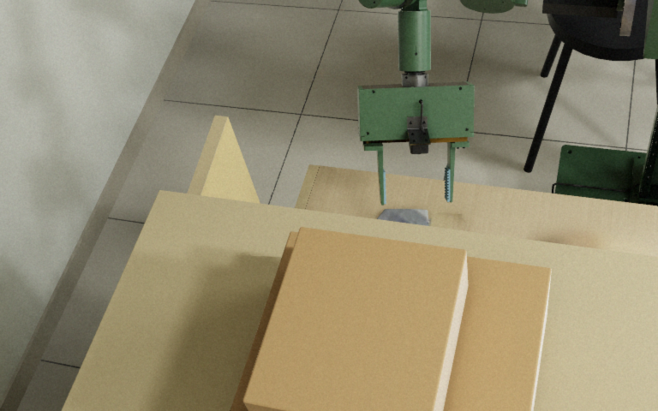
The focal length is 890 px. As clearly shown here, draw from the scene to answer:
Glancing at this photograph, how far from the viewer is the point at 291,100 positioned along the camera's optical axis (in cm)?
274.2

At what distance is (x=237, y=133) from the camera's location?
106.25 inches

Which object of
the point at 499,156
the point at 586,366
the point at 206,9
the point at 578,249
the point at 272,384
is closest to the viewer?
the point at 272,384

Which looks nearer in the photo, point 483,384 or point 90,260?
point 483,384

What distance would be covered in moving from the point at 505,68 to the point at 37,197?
140.3cm

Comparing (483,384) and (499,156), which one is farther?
(499,156)

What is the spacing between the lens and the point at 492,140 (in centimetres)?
253.4

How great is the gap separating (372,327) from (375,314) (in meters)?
0.012

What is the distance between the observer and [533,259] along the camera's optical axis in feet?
2.986

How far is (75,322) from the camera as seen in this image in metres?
2.394

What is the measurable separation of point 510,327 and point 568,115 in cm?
188.8

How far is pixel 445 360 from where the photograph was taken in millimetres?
704

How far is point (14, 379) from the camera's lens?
2.243 metres

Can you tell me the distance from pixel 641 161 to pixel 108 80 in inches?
56.98

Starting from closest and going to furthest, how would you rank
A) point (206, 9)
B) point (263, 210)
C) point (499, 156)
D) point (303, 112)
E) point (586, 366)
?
point (586, 366), point (263, 210), point (499, 156), point (303, 112), point (206, 9)

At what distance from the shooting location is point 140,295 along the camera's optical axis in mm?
957

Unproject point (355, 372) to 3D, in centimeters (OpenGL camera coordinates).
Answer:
(2.1, -13.3, -70.3)

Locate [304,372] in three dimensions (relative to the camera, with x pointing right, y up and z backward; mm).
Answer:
(-20, -134, -710)

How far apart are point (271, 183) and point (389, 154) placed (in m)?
0.352

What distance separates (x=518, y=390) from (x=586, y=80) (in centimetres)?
203.4

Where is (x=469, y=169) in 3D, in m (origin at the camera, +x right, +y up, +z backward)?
(0.396, 0.100, -2.487)

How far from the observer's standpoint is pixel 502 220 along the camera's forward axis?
146.4cm

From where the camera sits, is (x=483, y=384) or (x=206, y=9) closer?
(x=483, y=384)
